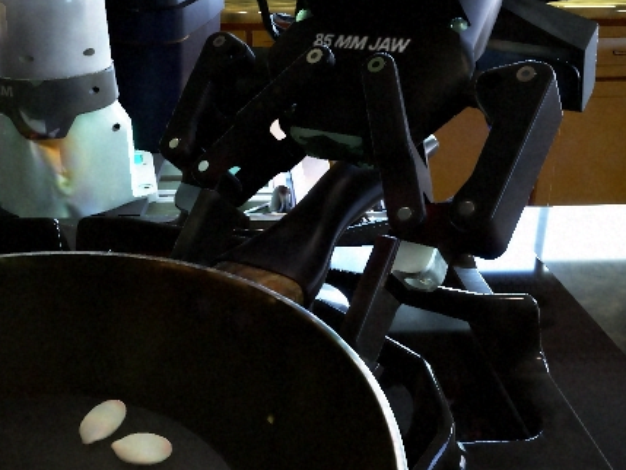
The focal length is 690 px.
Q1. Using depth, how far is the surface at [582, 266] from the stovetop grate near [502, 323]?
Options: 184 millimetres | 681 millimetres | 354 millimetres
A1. 184 millimetres

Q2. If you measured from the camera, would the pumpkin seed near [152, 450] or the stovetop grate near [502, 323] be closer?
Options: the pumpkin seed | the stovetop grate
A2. the pumpkin seed

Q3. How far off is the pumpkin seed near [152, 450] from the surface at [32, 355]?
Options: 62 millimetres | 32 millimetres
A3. 62 millimetres

